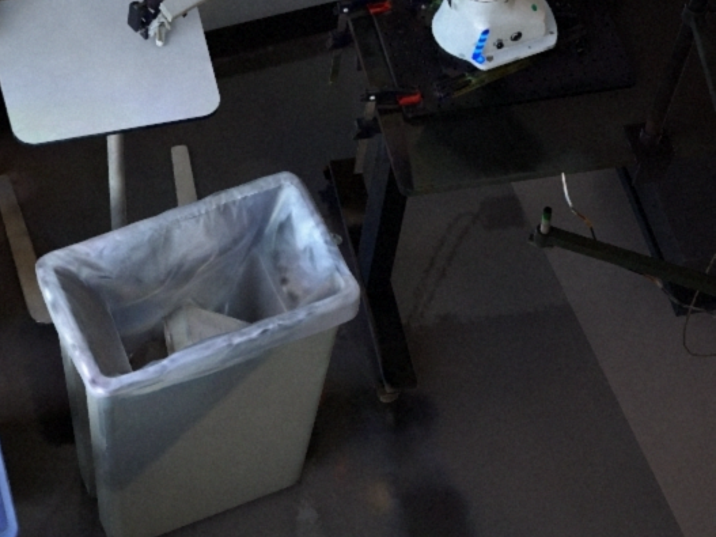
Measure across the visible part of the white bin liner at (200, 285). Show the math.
Physical size ≈ 51.3 cm
Edge pixels: (59, 336), (339, 236)
Apparent size = sqrt((339 - 59)^2 + (336 - 236)^2) = 297 px
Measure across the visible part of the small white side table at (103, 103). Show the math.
Physical size ≈ 40.2 cm
Edge pixels: (11, 126), (214, 76)
Apparent size = sqrt((214 - 11)^2 + (126 - 76)^2) = 209 px
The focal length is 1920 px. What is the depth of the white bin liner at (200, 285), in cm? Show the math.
Depth = focal length * physical size / apparent size = 1920 * 51.3 / 297 = 331.6 cm
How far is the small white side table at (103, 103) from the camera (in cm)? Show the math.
Depth = focal length * physical size / apparent size = 1920 * 40.2 / 209 = 369.3 cm
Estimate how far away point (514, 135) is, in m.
3.390
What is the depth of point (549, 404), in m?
3.995
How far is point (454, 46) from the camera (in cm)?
340.8
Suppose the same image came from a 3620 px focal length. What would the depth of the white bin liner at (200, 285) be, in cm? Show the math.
Depth = focal length * physical size / apparent size = 3620 * 51.3 / 297 = 625.3 cm
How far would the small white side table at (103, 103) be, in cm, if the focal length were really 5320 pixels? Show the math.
Depth = focal length * physical size / apparent size = 5320 * 40.2 / 209 = 1023.3 cm
